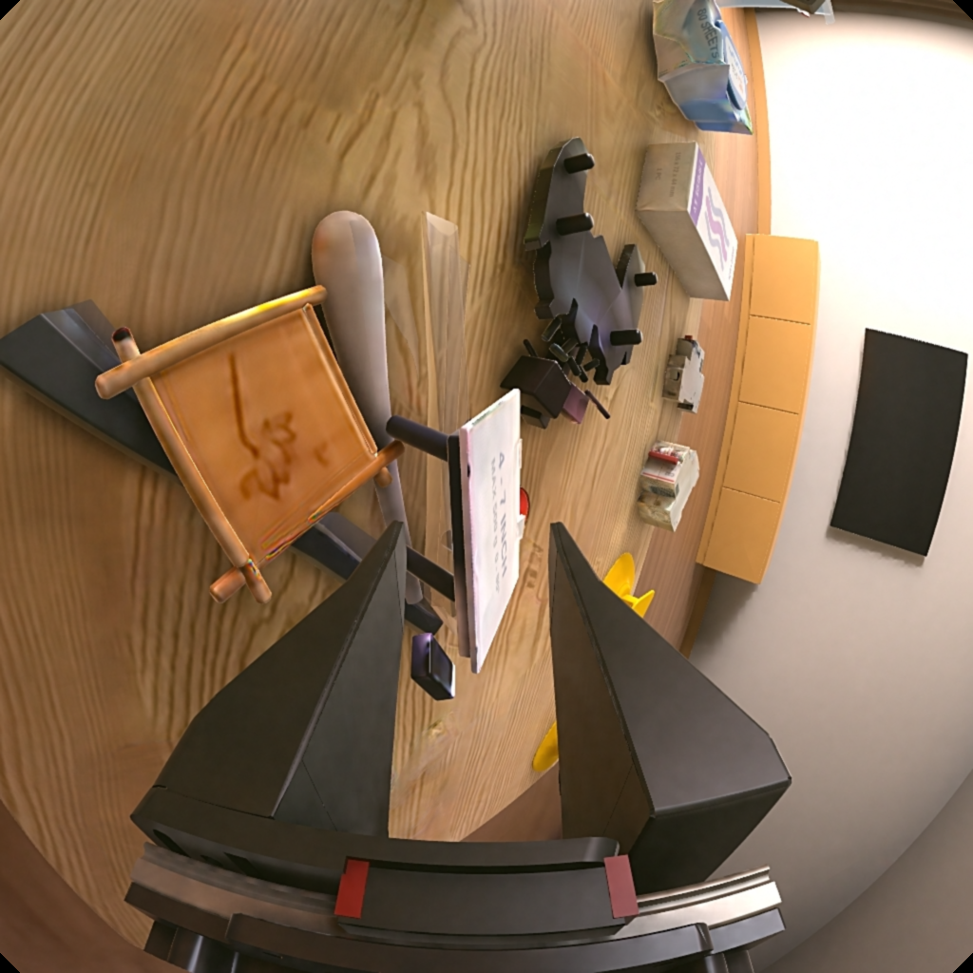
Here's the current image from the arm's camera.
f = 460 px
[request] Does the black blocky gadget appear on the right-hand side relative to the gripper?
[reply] Yes
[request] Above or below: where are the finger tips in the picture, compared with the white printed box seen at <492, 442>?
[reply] Below
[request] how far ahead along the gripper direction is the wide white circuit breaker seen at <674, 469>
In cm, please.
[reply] 27.5
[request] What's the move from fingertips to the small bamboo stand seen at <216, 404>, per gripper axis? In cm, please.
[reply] 7.3 to the left; 4.3 up; 1.2 forward
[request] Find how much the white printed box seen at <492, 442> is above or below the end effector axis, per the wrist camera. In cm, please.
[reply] 1.6 up
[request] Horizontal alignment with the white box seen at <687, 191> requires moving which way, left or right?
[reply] right
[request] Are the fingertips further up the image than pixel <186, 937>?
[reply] Yes
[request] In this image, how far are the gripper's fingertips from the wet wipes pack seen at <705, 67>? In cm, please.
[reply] 44.6
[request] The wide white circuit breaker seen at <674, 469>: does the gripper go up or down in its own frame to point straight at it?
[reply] down
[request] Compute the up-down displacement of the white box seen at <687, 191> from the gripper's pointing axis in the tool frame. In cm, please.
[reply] 16.1 up
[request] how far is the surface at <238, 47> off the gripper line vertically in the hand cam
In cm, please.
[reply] 17.0 up
